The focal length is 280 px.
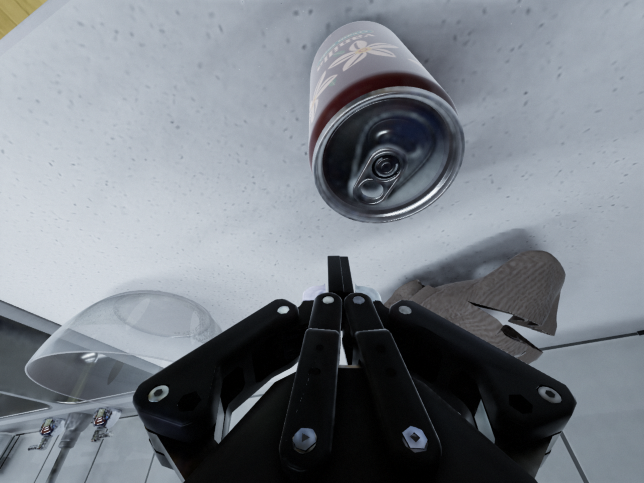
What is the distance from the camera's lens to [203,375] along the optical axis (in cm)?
8.5

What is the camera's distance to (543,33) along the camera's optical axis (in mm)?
161

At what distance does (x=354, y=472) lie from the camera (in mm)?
64

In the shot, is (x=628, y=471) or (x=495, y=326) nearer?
(x=495, y=326)

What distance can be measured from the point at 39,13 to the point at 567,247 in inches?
17.67

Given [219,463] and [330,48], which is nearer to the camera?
[219,463]

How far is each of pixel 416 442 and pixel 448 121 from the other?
0.092 meters

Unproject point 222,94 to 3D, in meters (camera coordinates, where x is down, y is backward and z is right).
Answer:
(-0.094, -0.181, -0.063)

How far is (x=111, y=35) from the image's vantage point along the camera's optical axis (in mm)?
157

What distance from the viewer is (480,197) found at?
0.806ft

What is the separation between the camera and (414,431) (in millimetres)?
66

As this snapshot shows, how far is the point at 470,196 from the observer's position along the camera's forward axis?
0.244 meters

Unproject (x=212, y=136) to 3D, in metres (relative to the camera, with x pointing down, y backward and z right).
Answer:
(-0.075, -0.200, -0.077)

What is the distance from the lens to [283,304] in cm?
11.5

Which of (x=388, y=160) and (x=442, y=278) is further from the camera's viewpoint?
(x=442, y=278)

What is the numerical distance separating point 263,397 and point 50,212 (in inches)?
11.10

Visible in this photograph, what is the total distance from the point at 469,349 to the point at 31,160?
306mm
